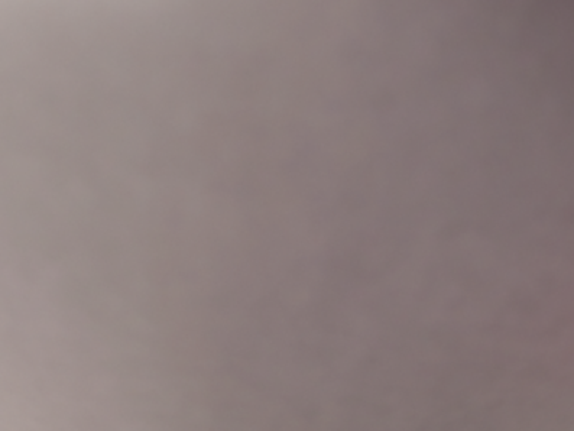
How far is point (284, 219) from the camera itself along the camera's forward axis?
0.063m

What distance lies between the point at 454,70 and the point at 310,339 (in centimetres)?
4.2

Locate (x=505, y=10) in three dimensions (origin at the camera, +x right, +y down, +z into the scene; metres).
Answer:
(0.023, -0.023, 0.049)

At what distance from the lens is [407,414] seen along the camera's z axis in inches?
3.20

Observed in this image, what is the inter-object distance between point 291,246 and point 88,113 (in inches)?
1.17

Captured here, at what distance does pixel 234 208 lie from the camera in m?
0.062

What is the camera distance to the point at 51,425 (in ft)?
0.282

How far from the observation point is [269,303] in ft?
0.227

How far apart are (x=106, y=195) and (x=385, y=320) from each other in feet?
0.136

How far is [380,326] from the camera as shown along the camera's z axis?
2.80 inches

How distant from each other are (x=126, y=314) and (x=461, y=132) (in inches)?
2.04

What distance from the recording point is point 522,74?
5.2 centimetres

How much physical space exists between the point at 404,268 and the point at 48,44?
0.052 meters

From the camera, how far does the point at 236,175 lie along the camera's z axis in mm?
60

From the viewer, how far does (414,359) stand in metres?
0.074

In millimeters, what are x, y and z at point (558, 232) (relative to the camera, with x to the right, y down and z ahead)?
(37, 1, 62)

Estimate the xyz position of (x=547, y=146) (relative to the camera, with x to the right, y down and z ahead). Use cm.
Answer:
(3.1, -0.9, 5.7)

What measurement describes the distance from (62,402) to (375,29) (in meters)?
0.079
